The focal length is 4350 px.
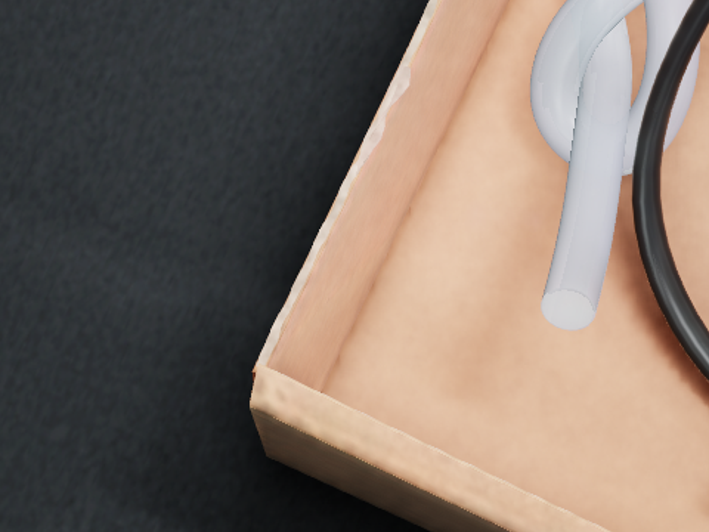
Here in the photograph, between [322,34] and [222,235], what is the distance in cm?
3.1

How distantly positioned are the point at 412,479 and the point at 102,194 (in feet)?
0.25

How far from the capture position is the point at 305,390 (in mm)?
544

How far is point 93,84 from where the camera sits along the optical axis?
59.6 centimetres

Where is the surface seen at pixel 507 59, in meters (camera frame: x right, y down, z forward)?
(0.021, -0.028, 0.592)

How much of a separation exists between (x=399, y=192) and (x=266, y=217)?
0.072 ft

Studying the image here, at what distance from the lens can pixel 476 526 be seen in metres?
0.55

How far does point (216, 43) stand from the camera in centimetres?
59.6

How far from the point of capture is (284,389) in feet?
1.79

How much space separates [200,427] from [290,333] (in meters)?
0.04

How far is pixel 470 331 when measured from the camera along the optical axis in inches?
22.99

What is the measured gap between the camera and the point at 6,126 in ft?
1.95

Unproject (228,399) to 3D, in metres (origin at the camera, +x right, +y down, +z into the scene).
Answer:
(-0.017, 0.018, 0.586)

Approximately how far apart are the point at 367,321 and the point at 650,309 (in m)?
0.04

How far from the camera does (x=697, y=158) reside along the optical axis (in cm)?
58.7

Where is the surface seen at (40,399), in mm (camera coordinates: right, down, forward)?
(-42, 18, 587)

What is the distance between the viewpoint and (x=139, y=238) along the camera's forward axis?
1.939 ft
